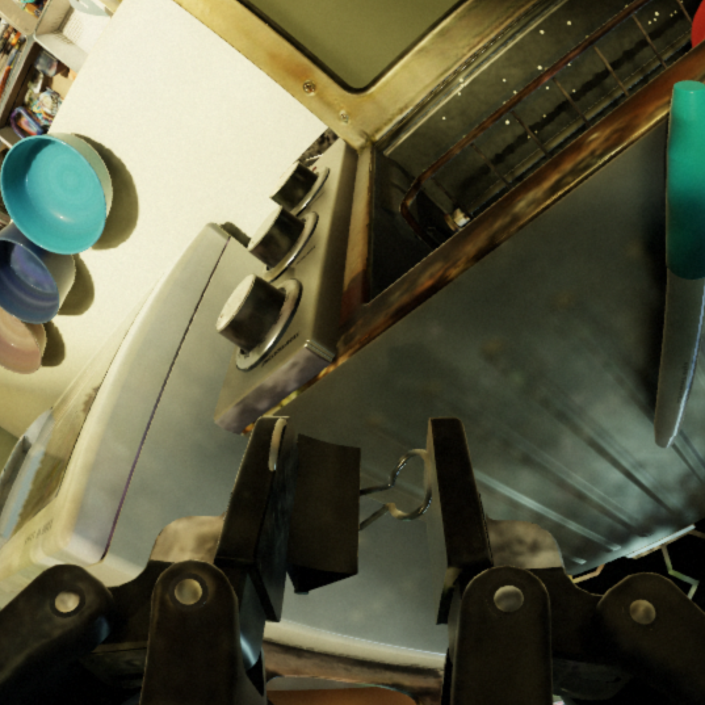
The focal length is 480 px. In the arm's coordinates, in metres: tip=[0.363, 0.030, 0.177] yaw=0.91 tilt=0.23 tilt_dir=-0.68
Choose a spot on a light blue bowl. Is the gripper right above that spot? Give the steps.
Light blue bowl: at (49, 171)
Where the gripper would land: (372, 115)
Gap right in the picture ≈ -0.301 m
Gap up in the picture ≈ -0.046 m
Picture right, in the arm's axes = (cos(yaw), sin(yaw)) = (cos(0.91), sin(0.91)) = (0.614, 0.790)
Picture up, in the arm's axes = (-sin(yaw), cos(yaw)) = (-0.790, 0.614)
Move = gap right · picture right + gap up · picture up = -0.301 · (0.614, 0.790) + (-0.046) · (-0.790, 0.614) = (-0.148, -0.266) m
New position = tip + move = (0.363, 0.030) + (-0.148, -0.266) = (0.215, -0.236) m
Length of the move = √((-0.148)² + (-0.266)²) = 0.304 m
Lined up (within 0.02 m)? 0.304 ≥ 0.02, so no
